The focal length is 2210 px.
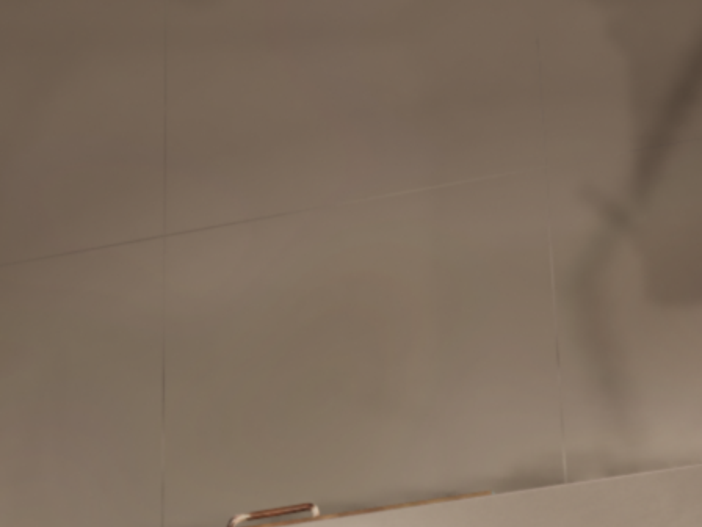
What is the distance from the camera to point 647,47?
3271mm

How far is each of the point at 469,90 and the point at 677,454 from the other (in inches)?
26.80

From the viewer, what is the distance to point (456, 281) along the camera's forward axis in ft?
10.608

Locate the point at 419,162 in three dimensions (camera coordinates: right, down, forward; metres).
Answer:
(0.102, -0.151, 3.334)

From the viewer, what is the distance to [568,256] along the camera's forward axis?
10.448 ft

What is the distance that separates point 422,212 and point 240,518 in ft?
3.586

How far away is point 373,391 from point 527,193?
36.7cm

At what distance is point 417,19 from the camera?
343.5cm

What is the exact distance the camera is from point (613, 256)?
10.363ft

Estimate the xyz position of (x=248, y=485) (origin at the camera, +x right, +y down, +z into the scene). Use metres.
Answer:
(-0.148, 0.321, 3.225)

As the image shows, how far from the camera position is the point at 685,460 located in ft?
9.839

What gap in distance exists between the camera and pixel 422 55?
3.406 m

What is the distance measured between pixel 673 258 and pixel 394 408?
0.455 m

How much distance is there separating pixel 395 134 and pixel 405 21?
193 millimetres

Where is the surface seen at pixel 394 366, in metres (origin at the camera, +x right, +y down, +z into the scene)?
(0.062, 0.148, 3.216)

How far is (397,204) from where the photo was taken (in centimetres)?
331.9

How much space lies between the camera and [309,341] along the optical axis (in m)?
3.282
